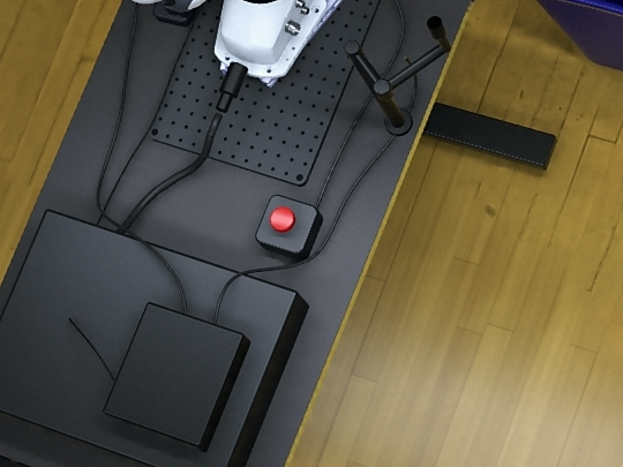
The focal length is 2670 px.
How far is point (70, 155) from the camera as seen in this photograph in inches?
183.14

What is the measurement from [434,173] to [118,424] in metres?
1.272

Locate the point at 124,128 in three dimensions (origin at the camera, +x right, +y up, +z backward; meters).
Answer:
(-0.326, 0.183, -4.642)

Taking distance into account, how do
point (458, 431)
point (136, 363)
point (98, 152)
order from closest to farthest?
point (136, 363), point (98, 152), point (458, 431)

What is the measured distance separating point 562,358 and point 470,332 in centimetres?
19.4

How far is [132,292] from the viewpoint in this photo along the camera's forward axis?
14.588 feet

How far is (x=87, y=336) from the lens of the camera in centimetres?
444.2

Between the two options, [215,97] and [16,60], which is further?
[16,60]

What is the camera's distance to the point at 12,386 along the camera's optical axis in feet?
14.591

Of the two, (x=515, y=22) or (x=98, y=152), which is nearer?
(x=98, y=152)

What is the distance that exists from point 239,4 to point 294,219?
1.248ft

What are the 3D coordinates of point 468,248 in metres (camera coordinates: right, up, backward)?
(0.316, -0.030, -5.366)

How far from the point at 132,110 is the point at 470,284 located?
38.94 inches

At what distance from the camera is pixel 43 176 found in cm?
564.2

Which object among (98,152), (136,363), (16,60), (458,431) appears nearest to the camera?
(136,363)

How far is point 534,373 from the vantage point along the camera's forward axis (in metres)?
5.256

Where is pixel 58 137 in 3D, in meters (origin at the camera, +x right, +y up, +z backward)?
(-0.538, 0.204, -5.661)

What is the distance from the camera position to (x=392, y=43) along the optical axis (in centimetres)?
456.6

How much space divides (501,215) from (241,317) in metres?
1.118

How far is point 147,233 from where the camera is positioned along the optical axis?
457.1 cm

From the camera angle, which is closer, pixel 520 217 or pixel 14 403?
pixel 14 403

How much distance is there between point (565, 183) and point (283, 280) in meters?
1.052

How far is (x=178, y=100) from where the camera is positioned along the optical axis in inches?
181.83
